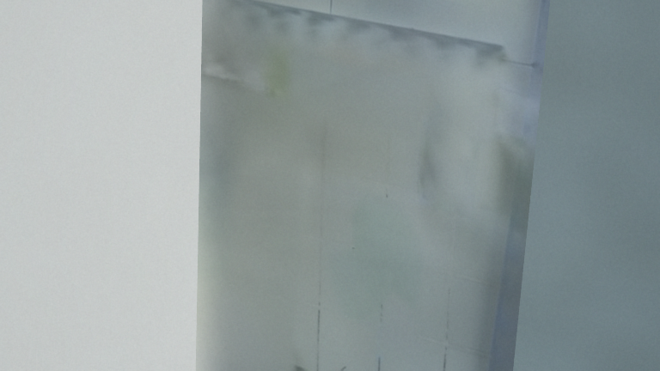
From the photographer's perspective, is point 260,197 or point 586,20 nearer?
point 586,20

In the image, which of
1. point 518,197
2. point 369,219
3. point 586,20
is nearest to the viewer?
point 586,20

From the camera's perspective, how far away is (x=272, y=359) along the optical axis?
200.1 centimetres

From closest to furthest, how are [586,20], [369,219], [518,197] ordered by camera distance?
[586,20], [518,197], [369,219]

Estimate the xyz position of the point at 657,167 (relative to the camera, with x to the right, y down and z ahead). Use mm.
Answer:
(377, -20, 1604)

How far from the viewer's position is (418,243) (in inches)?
71.38

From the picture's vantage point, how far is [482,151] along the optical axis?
172.7 centimetres

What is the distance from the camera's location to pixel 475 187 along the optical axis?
1.745 metres

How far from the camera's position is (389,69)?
5.810 ft

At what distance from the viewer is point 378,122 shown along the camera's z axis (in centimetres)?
180.0

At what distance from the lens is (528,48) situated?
1.658 metres

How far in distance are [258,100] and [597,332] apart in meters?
0.553

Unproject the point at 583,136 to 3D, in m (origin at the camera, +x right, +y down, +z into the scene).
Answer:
(0.299, -0.057, 1.645)

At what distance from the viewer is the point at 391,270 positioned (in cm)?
184.8

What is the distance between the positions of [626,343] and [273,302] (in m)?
0.525

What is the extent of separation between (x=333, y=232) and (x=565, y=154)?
367mm

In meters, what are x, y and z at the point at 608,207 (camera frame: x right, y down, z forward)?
(0.329, 0.026, 1.651)

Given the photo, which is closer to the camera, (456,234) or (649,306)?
(649,306)

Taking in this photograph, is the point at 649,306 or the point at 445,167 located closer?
the point at 649,306

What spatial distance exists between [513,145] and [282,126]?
1.130 feet

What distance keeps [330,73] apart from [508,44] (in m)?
0.262

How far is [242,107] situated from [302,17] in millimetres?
167

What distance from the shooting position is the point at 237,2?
187.6 cm
